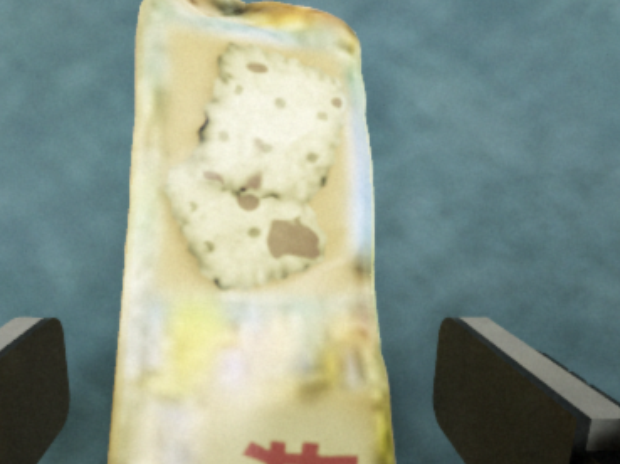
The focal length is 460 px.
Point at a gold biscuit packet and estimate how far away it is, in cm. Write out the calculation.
Pixel: (242, 392)
Opposite edges: (119, 326), (378, 326)
Span in pixels = 378 - 119 = 259 px
Real span ~ 4.4 cm
Depth = focal length * real span / span in pixels = 460 * 4.4 / 259 = 7.8 cm
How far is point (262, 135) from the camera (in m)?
0.090
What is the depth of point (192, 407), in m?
0.073
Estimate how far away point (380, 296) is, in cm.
13.8
